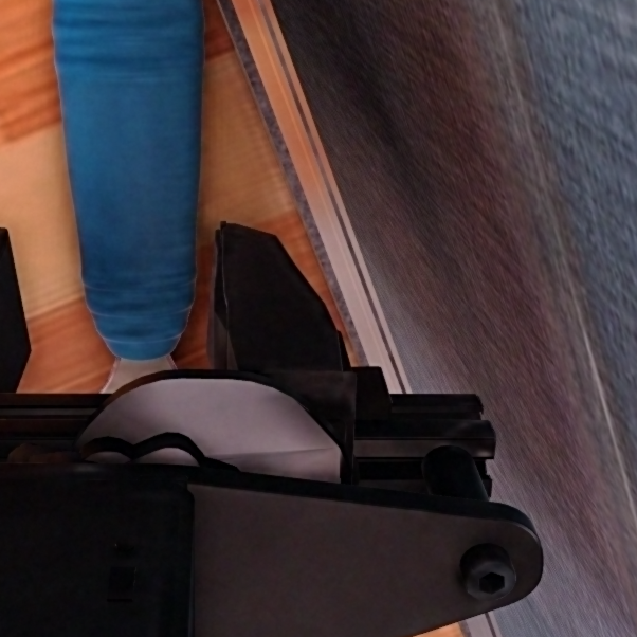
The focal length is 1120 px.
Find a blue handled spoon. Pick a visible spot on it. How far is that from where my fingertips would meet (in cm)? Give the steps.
Where the fingertips would meet: pixel (117, 291), depth ≈ 18.1 cm
Blue handled spoon: pixel (142, 7), depth ≈ 16.8 cm
Forward = object depth − fingertip depth = 16.8 − 18.1 = -1.3 cm
Right of the fingertips ≈ 0.5 cm
Down from the fingertips ≈ -4.3 cm
Straight-line distance = √(forward² + right² + down²) = √((-1.3)² + 0.5² + (-4.3)²) = 4.5 cm
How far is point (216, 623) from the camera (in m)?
0.124
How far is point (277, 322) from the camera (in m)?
0.141
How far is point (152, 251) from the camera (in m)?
0.182
